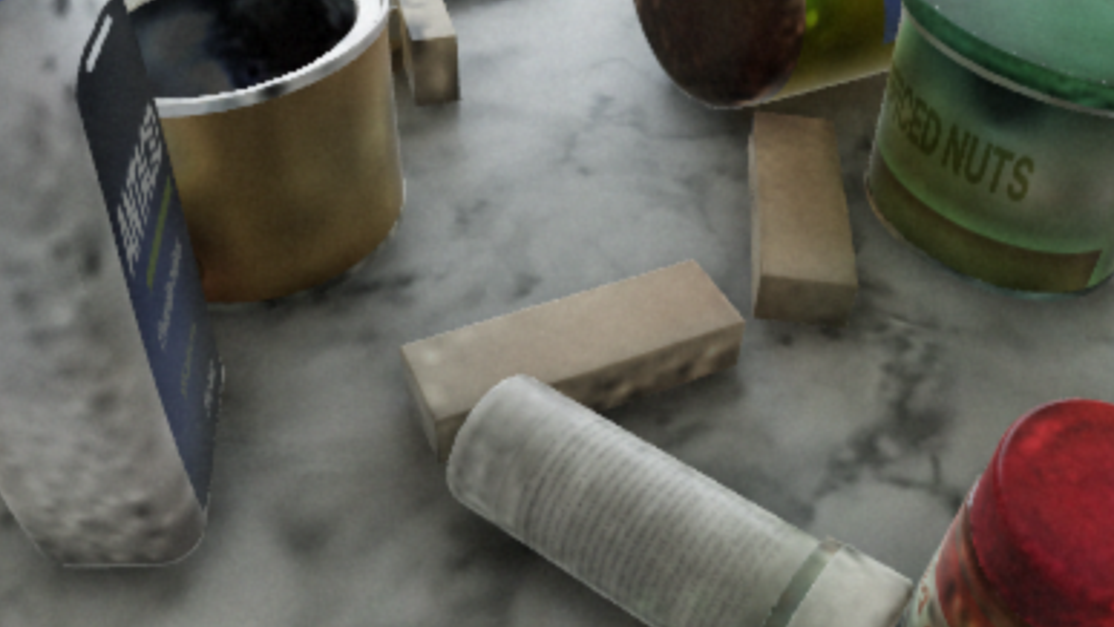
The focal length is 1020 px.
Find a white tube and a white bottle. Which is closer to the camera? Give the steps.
White tube: at (646, 516), depth ≈ 17.5 cm
White bottle: at (50, 225), depth ≈ 14.1 cm
Depths: 14.1 < 17.5
Closer to the camera: white bottle
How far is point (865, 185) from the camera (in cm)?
28.7
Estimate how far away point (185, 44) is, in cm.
28.5
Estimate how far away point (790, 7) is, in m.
0.266
